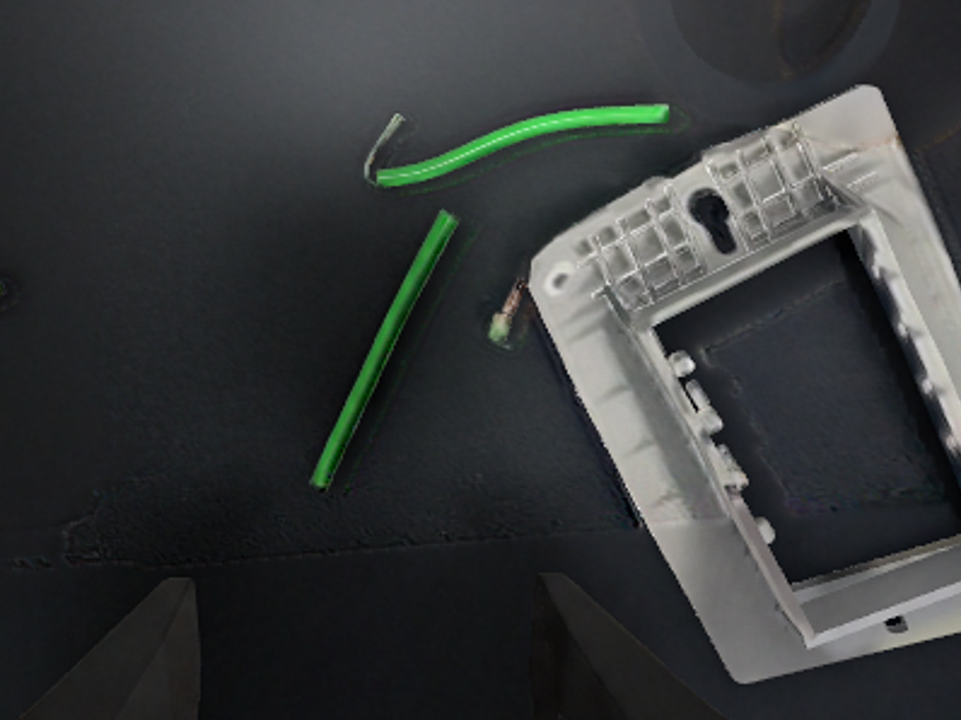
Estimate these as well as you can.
[INFO] gripper advance to level with the green wire offcut at pixel x=421, y=274 (mm): 75
[INFO] wrist-cam end effector alignment to the green wire offcut at pixel x=421, y=274 (mm; use signs: + is right and up): [10, 9]
[INFO] fingertips → pixel x=694, y=532 (mm): 97
